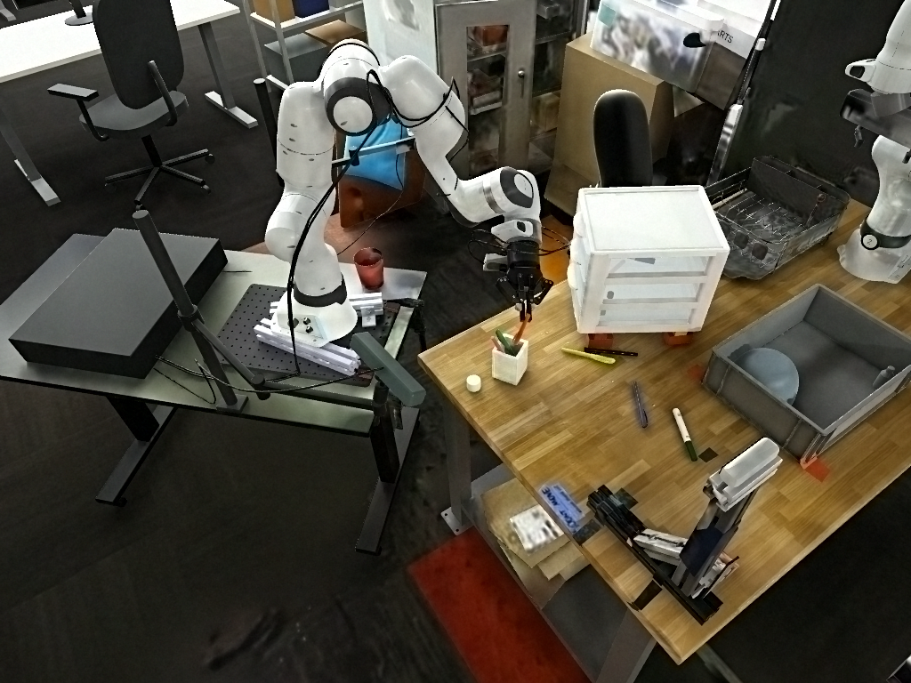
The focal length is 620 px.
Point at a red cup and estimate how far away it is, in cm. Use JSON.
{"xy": [367, 268], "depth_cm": 171.2}
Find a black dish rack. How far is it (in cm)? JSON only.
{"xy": [781, 224], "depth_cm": 188.7}
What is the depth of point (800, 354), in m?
1.555
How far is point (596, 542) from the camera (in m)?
1.235
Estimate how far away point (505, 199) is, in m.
1.335
